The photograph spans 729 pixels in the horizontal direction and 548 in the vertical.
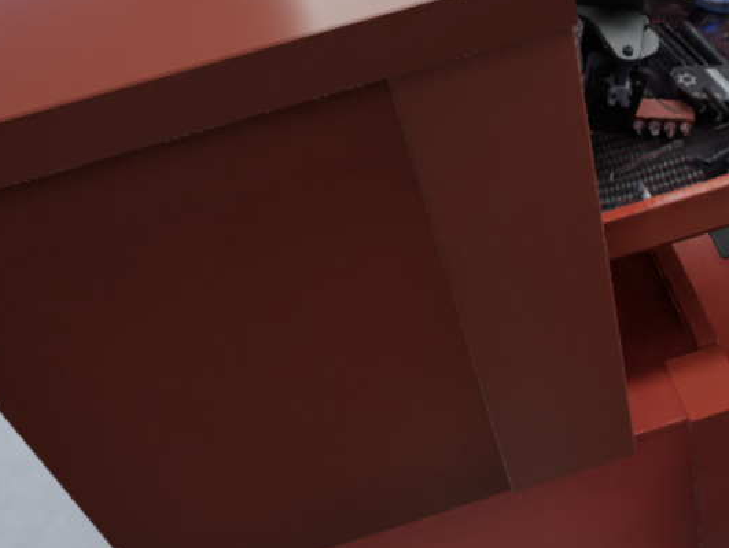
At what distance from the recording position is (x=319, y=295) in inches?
19.39

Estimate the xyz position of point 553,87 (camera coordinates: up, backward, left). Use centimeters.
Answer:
(7.0, -42.7, -7.1)

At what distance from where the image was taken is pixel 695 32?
63.6cm

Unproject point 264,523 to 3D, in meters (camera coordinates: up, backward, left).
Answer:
(-0.124, -0.607, 0.048)

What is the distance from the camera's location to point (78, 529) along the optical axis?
5.036 feet

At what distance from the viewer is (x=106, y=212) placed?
441 millimetres

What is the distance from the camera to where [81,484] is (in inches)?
21.91

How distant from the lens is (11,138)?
40.5 centimetres

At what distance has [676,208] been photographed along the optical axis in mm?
542

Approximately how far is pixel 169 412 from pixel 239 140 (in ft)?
0.51

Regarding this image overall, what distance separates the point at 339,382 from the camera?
0.54m

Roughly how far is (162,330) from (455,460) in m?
0.18

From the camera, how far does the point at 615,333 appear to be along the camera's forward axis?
542 millimetres

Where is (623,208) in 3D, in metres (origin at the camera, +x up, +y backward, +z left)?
(0.031, -0.537, -0.122)
